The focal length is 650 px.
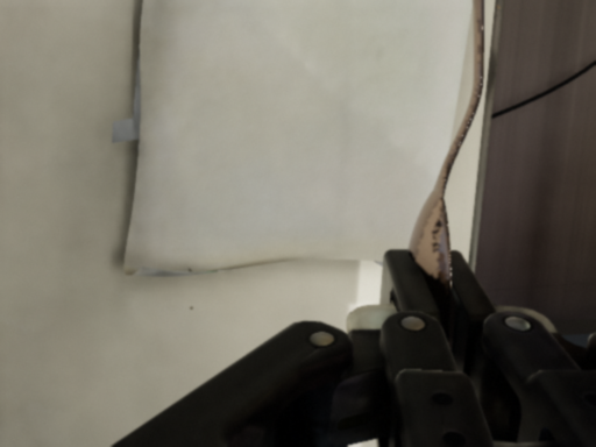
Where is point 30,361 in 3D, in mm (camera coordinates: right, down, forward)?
(-99, 51, 239)

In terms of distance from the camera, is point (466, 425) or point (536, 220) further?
point (536, 220)

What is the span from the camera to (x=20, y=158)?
8.92 inches

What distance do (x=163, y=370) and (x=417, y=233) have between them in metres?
0.141

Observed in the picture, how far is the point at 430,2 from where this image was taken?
26.5cm

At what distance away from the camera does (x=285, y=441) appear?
0.126 m

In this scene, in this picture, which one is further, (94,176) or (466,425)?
(94,176)

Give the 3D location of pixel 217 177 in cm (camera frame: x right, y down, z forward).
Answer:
(-3.0, -1.7, 24.3)

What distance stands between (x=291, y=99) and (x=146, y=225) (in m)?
0.074

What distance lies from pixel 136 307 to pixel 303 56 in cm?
11.7

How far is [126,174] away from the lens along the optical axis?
0.792 feet

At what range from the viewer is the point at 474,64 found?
16.6 centimetres

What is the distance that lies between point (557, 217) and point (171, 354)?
4.474 feet

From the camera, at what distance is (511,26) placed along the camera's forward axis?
1.334 meters

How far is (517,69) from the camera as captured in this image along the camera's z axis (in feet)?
4.452

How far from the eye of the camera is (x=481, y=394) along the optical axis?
0.426ft

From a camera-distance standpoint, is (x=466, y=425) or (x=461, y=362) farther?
(x=461, y=362)

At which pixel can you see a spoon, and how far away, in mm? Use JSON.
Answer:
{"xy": [433, 224], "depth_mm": 155}
